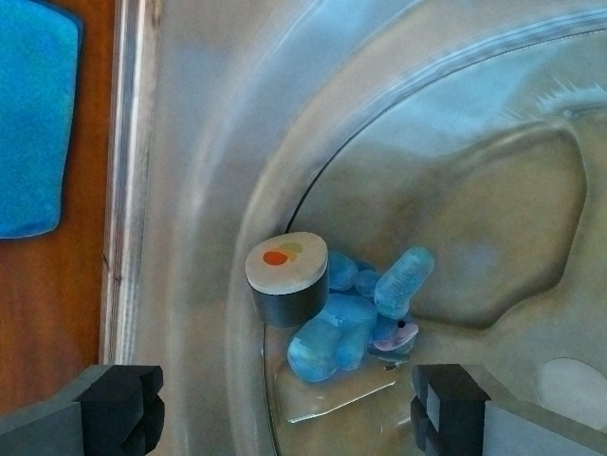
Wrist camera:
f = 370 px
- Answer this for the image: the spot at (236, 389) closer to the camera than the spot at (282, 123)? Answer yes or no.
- no
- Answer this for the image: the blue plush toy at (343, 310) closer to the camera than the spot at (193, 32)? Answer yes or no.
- no
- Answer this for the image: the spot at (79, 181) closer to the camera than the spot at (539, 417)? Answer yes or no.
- no
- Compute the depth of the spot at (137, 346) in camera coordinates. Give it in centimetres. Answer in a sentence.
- I'd say 21.0cm.
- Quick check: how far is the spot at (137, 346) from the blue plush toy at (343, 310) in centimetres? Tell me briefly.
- 11.9cm
